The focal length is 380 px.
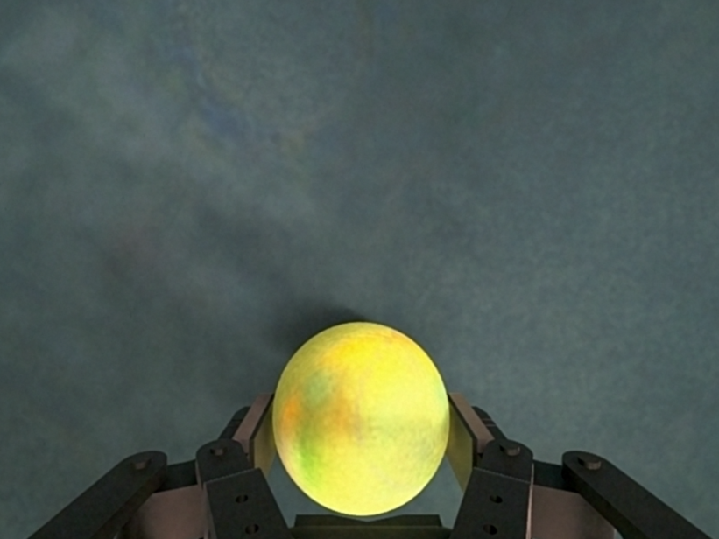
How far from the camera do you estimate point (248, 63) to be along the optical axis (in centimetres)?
16.7

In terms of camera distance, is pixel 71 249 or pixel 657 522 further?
pixel 71 249

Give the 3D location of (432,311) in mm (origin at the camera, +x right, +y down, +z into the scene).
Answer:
(34, 19, 179)

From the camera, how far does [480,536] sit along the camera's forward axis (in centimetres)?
7.0

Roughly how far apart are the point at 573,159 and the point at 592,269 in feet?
0.172

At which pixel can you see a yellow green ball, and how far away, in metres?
[367, 404], 0.116 metres

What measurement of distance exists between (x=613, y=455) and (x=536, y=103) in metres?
0.171

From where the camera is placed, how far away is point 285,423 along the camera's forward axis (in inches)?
4.91

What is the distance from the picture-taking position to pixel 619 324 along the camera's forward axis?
0.597ft

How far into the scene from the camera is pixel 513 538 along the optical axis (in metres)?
0.069

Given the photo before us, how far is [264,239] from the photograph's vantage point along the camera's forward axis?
0.174 meters

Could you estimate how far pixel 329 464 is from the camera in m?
0.115

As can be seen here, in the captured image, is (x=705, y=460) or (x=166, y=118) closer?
(x=166, y=118)

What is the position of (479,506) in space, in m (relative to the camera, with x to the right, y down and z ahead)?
(0.024, 0.046, 0.077)

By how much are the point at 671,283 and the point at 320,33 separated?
0.201 meters

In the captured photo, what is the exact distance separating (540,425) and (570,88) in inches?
6.26

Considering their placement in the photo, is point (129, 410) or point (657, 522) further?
point (129, 410)

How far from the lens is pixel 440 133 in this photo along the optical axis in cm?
17.2
